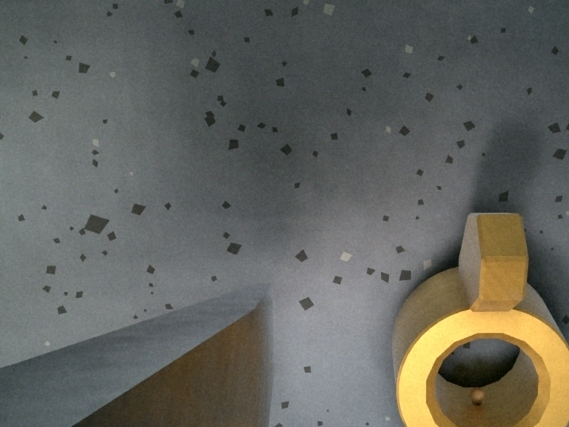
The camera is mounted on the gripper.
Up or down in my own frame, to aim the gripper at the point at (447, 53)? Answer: Up.
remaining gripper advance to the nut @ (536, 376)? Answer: 1.5 centimeters.
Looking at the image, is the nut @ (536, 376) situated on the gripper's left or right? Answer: Right.
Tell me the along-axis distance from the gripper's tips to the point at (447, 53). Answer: 2.8 centimeters.
